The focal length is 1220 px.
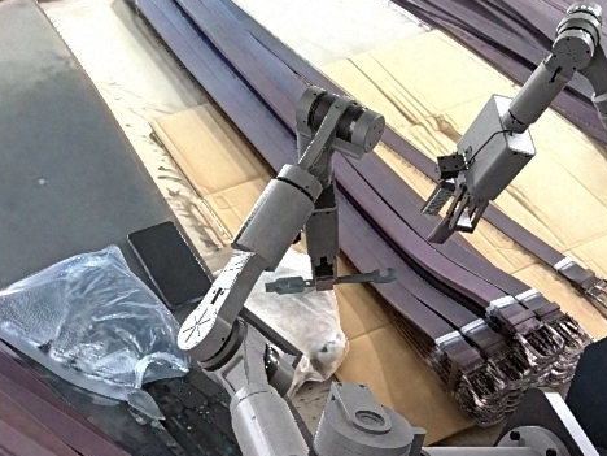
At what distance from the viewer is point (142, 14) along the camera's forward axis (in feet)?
7.584

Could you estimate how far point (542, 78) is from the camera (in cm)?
149.4

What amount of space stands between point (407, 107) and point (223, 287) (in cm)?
94.0

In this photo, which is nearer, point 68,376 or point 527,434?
point 527,434

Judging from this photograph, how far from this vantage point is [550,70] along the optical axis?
58.66 inches

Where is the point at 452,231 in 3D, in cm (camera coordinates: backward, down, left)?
(-167.0, 0.6, -19.9)

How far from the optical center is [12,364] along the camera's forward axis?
162.2cm

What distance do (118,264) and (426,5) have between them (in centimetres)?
97.3

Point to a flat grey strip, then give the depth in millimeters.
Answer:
[167, 411], 1576 millimeters

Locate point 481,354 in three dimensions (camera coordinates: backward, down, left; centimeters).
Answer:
(-167.8, 17.2, -24.2)

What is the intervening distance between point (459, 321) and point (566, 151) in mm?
514

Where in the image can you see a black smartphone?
(186, 282)

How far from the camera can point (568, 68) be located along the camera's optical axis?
1485mm

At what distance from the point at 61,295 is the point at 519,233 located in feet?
2.437

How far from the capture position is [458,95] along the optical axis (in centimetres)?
219.8

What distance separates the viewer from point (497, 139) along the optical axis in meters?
1.552

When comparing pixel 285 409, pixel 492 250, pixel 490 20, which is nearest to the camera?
pixel 285 409

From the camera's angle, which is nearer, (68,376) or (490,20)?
(68,376)

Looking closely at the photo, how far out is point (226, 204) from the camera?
6.456ft
